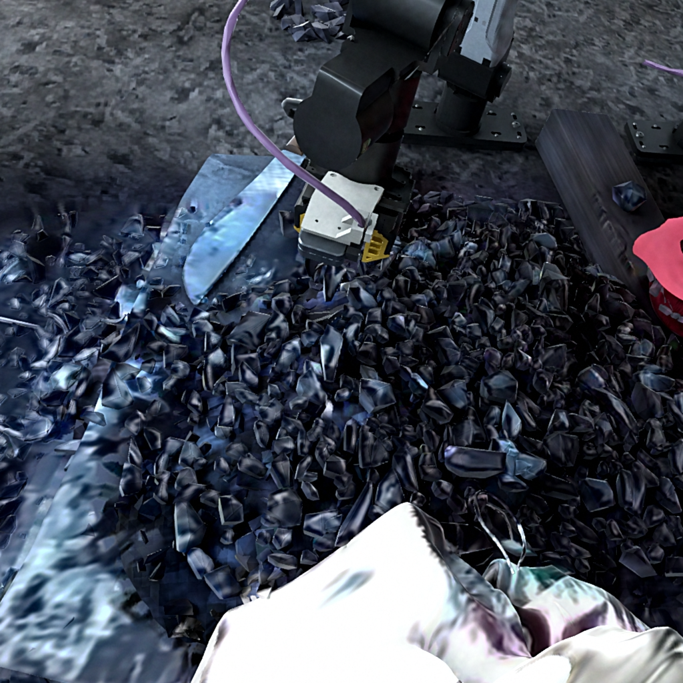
Q: What depth would a depth sensor at the camera report for the blade at pixel (x=231, y=221) in millimeters?
A: Roughly 820 millimeters.
Q: Estimate the distance that separates the blade at pixel (x=231, y=221) and point (x=588, y=572). Answer in millimeters.
A: Looks like 543 millimeters.
Q: Quick one: depth of point (x=588, y=572) in millimeters?
A: Its depth is about 638 millimeters.
Q: How far does the camera sit from point (x=300, y=510) in millimeters?
A: Point (x=300, y=510) sits about 555 millimeters away.
Q: Using depth, how far is point (x=13, y=559) from point (x=300, y=510) in millimeters?
A: The distance is about 262 millimeters.
Q: How far from the camera would you say point (x=460, y=545) is in millimeters?
A: Roughly 571 millimeters from the viewpoint.
Q: Report the depth value at point (x=13, y=559). Answer in millimeters.
A: Depth: 596 millimeters.
Q: Has point (x=405, y=411) got more than 1000 millimeters of space between it and the camera? True or false?
A: false
